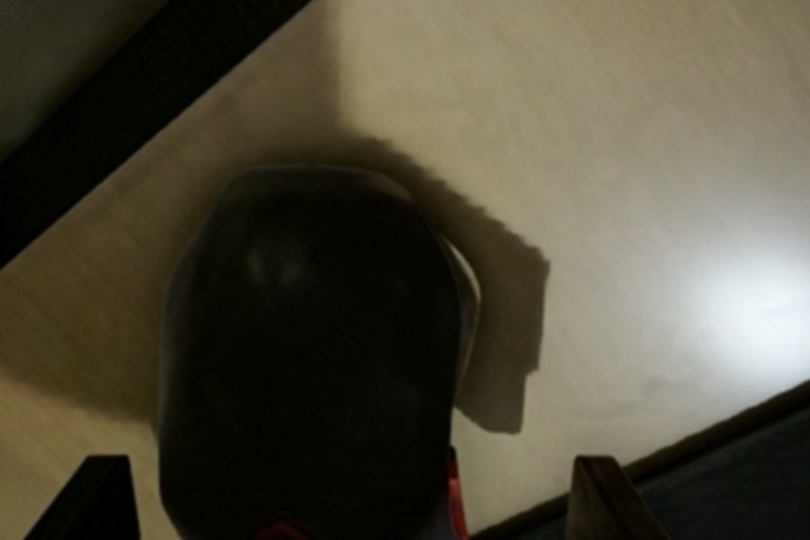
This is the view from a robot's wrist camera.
<question>Which way, and how far, should the hand shift sideways to be centered on the spot at (5, 327) in inches? No need to be exact. Tell me briefly.</question>
<answer>4 in to the left, more or less.</answer>
<question>gripper has to go right for the spot at (547, 267)? Return a boolean.</question>
<answer>True</answer>
<question>The spot at (495, 76) within 6 in of the fingers' ends? Return a boolean.</question>
<answer>True</answer>
<question>What distance along the pointing axis separates the jaws from the spot at (5, 327) in inches? No need to be exact. Tell me briefly.</question>
<answer>Roughly 1 in ahead of the tips.</answer>
